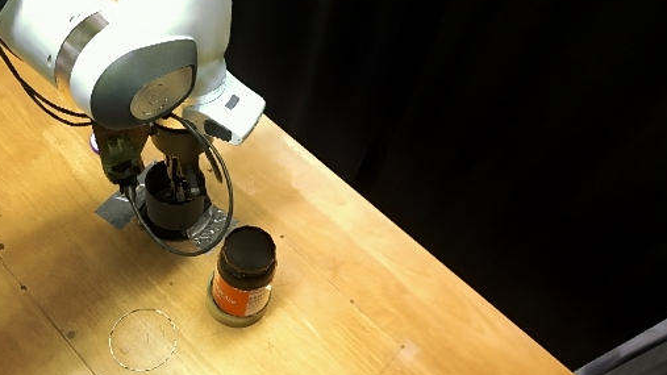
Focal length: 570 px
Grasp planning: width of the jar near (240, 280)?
Close to 7.0 centimeters.
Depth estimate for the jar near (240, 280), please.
Roughly 64.2 centimeters.
